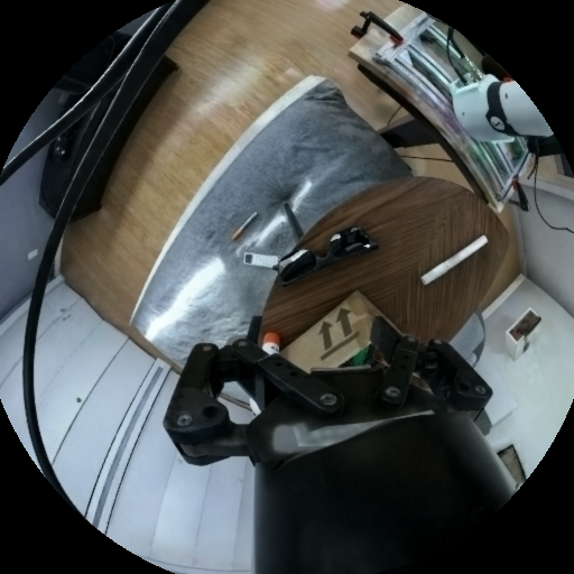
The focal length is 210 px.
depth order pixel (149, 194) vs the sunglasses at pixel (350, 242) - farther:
pixel (149, 194)
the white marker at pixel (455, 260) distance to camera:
0.257 m
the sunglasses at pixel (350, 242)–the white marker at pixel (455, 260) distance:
0.186 m
